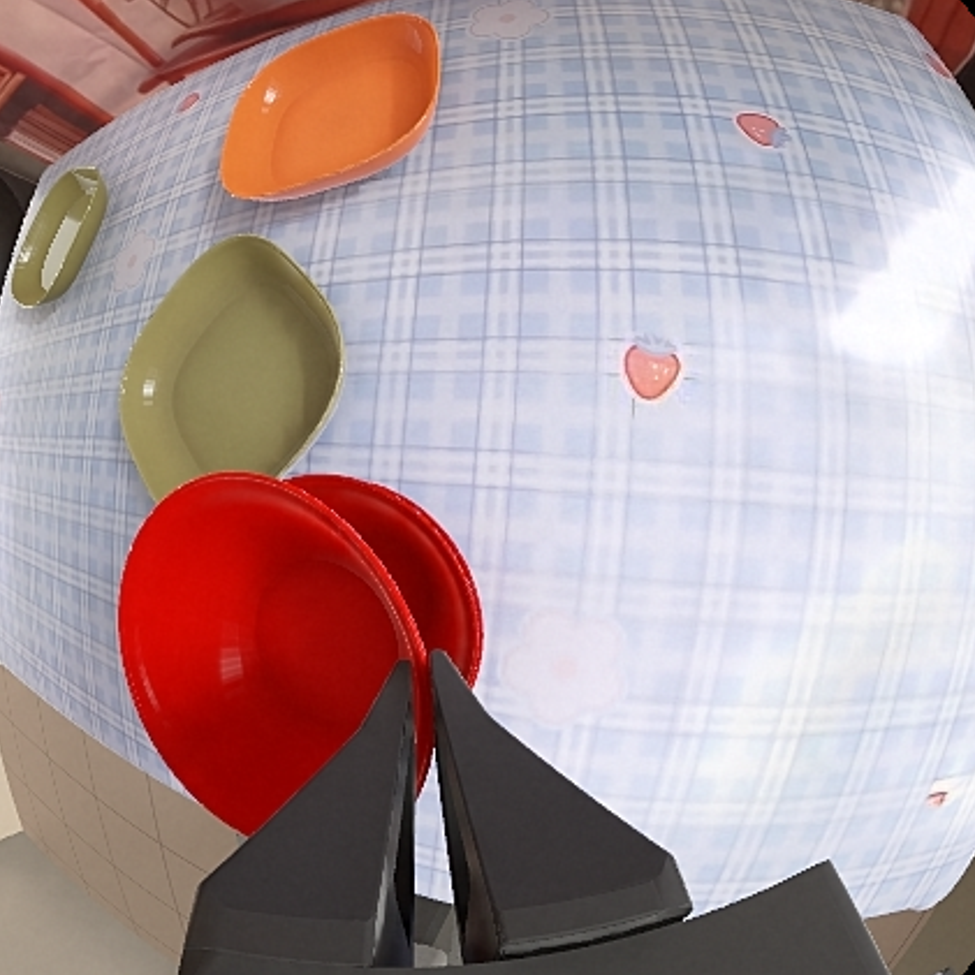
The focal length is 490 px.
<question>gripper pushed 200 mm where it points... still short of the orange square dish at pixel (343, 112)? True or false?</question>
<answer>true</answer>
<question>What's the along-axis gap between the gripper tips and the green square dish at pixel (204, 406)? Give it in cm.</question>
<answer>Estimated 18.5 cm.</answer>
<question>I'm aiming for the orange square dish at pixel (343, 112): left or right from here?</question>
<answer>left</answer>
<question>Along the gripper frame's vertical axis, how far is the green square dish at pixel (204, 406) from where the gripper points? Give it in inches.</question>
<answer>Move the gripper 1.0 in up.</answer>
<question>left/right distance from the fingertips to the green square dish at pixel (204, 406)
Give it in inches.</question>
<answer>Just about 4.8 in left.</answer>
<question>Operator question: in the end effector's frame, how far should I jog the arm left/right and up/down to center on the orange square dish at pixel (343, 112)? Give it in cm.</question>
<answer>It's 4.2 cm left and 20.7 cm up.</answer>
